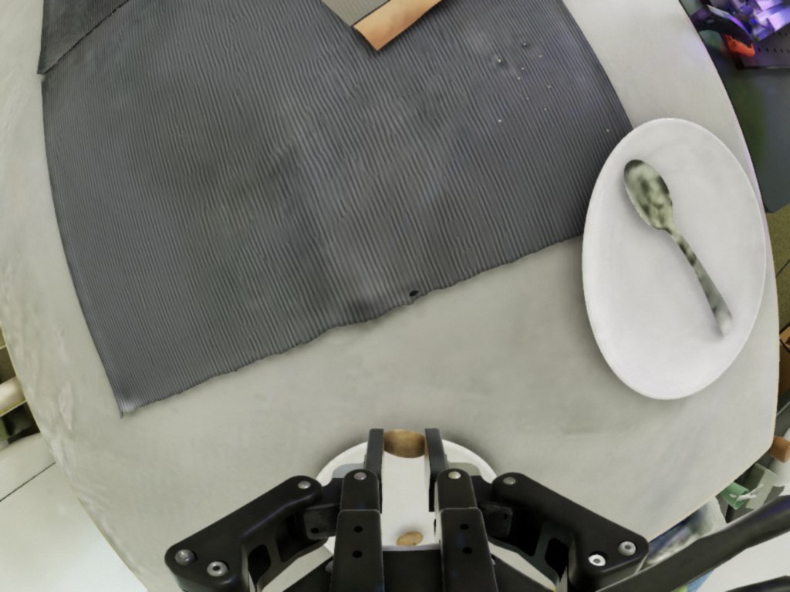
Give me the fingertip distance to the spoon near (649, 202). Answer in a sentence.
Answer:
Distance from the claw tips to the spoon near (649, 202) is estimated at 210 mm.
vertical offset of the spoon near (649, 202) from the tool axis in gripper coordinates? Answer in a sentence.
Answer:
The gripper's vertical error to the spoon near (649, 202), expressed in its own frame, is 127 mm up.
